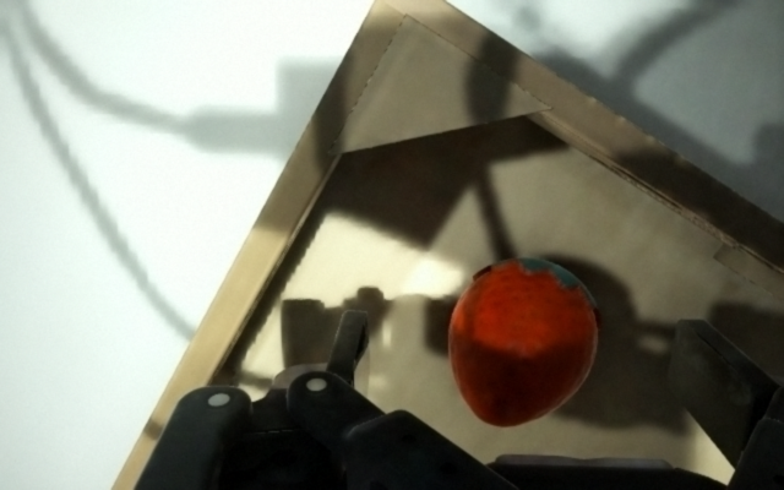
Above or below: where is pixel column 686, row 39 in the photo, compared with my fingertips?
In the photo, pixel column 686, row 39 is above the fingertips.
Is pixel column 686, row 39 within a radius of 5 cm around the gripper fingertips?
no
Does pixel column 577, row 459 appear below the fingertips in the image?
Yes.
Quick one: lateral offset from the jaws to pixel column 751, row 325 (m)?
Estimate: 0.083 m right.
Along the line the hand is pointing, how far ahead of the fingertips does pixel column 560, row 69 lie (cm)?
Around 2.2 cm to go.
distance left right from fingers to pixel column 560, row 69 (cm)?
About 1.4 cm right.
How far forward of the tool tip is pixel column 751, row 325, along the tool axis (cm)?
About 1.7 cm along the axis.
